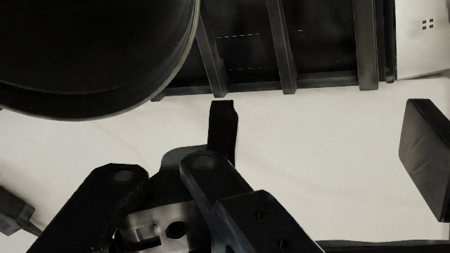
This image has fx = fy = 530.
Question: Sighting down the gripper, is the cast iron grate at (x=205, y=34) within 4 cm of that line? Answer yes or no.
Answer: No

Question: Sighting down the gripper, is the surface at (x=120, y=82) within 5 cm of that line? Answer yes or no.
Answer: No

Question: The gripper needs to line up with the surface at (x=26, y=67); what side-to-side move does that take?
Answer: From here, 14.9 cm left.

Question: Quick one: lateral offset from the jaws to the dark pot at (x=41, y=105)?
Answer: It's 13.8 cm left.

Question: Question for the scene: gripper goes 20 cm ahead in its facing direction — is the cast iron grate still beyond it? Answer yes or no.
Answer: Yes

Question: How far ahead of the fingertips, along the approach axis, is the dark pot?
Answer: The dark pot is 12.9 cm ahead.

